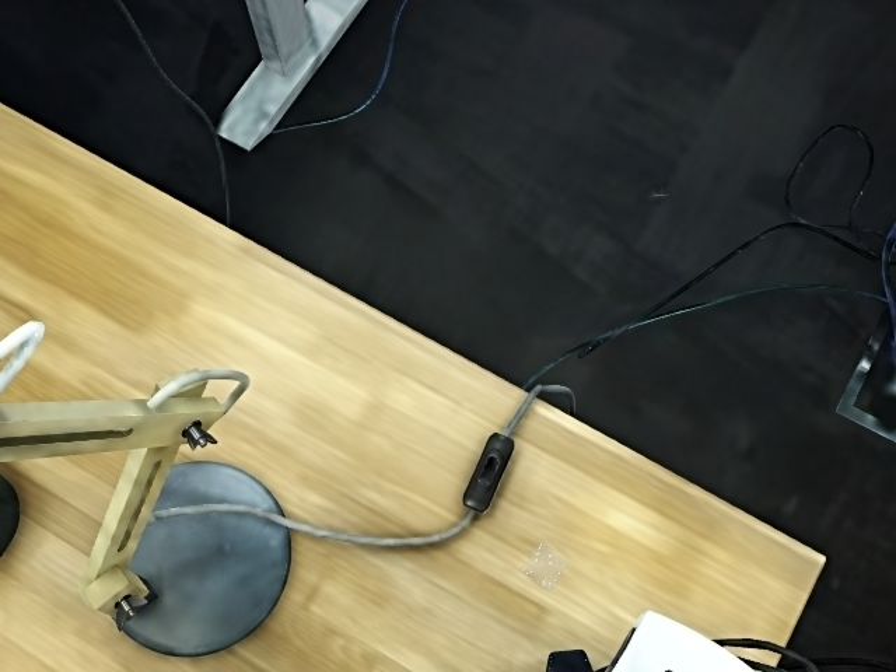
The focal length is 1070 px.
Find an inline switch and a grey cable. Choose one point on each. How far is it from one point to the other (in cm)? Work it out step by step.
Inline switch: pixel (478, 485), depth ≈ 83.5 cm
Grey cable: pixel (566, 391), depth ≈ 94.2 cm
Offset in the image plane ≈ 10.5 cm
Depth offset = 94.2 − 83.5 = 10.7 cm
Distance = √(offset in the image plane² + depth offset²) = √(10.5² + 10.7²) = 15.0 cm
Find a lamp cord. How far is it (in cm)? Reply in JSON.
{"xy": [157, 515], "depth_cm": 76.4}
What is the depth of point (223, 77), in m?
1.857
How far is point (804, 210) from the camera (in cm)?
174.7
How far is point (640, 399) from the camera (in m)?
1.643
